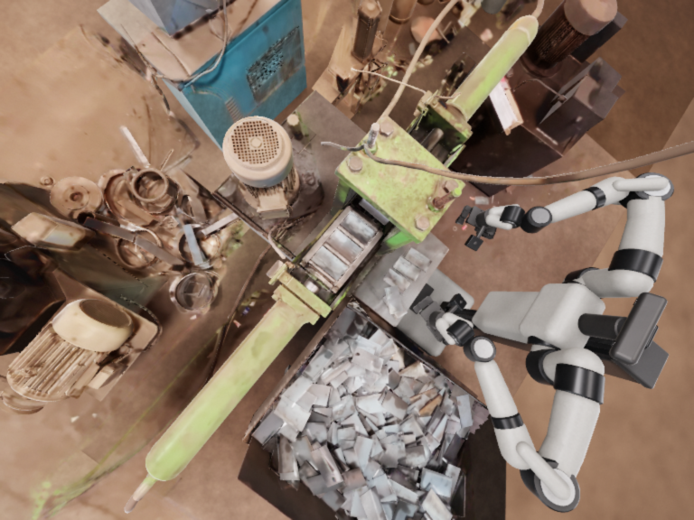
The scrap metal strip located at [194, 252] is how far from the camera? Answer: 63.3 inches
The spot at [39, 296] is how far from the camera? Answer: 39.4 inches
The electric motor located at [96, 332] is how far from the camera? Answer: 35.4 inches
